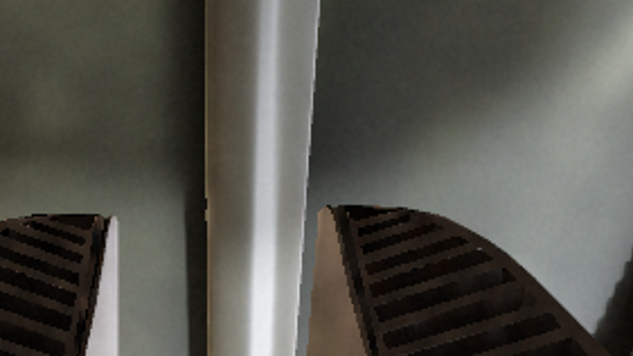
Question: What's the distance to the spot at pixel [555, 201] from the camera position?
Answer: 19.1 cm

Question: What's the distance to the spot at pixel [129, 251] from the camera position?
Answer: 21.2 cm

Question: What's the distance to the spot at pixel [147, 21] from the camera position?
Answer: 17.6 cm

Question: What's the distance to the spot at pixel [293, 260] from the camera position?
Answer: 19.2 cm

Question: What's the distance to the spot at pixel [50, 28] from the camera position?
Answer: 17.9 cm

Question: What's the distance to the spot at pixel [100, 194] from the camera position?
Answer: 20.2 cm

